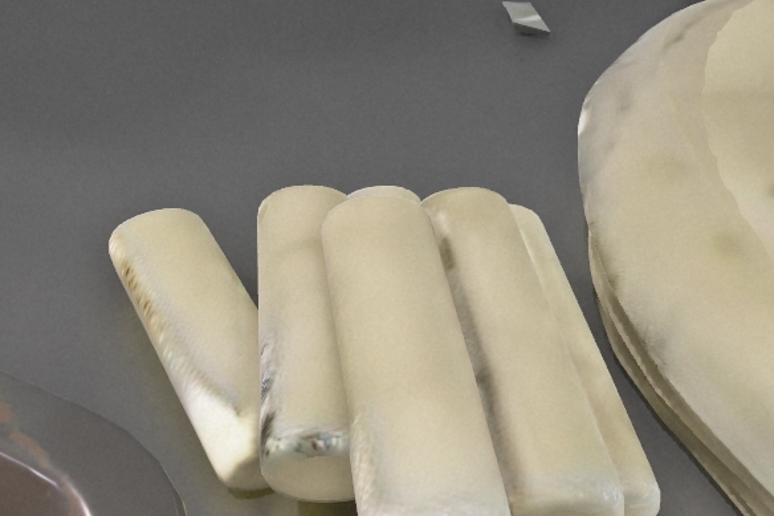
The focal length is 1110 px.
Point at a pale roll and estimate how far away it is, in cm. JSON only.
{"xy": [416, 506], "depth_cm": 14.9}
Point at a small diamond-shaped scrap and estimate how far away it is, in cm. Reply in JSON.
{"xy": [521, 15], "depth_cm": 33.1}
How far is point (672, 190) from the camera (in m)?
0.214
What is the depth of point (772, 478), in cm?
17.4
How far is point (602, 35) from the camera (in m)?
0.327
